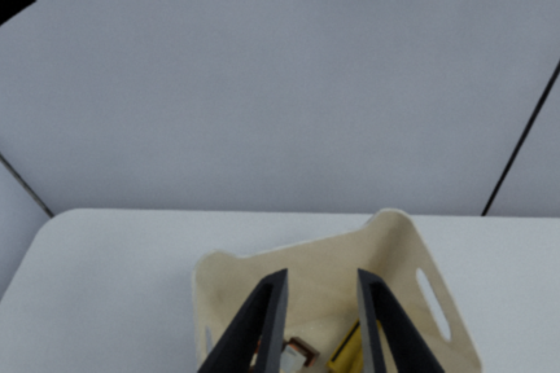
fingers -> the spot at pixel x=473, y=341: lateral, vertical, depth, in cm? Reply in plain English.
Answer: In the end effector's own frame, reaching the spot at pixel x=473, y=341 takes a move of 6.5 centimeters to the right, 5.6 centimeters down and 3.5 centimeters forward.
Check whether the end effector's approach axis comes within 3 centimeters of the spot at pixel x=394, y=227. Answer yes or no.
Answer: No.
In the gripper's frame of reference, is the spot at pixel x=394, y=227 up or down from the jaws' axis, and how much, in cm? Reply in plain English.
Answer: The TCP, moving up or down in gripper coordinates to center on the spot at pixel x=394, y=227, needs to go 3.4 centimeters down.
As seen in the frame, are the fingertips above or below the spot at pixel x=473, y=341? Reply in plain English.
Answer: In the frame, the fingertips are above the spot at pixel x=473, y=341.
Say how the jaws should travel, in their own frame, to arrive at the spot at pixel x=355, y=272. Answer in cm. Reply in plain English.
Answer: The fingertips will meet the spot at pixel x=355, y=272 after a gripper-frame move of 1.9 centimeters to the right, 7.7 centimeters down and 12.3 centimeters forward.
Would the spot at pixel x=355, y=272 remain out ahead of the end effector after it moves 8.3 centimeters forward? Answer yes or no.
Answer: Yes.
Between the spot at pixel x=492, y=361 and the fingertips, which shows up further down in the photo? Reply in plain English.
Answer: In the photo, the spot at pixel x=492, y=361 appears further down.
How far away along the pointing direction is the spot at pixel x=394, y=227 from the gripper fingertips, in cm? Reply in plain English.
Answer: The approach depth from the fingertips to the spot at pixel x=394, y=227 is about 10.4 centimeters.
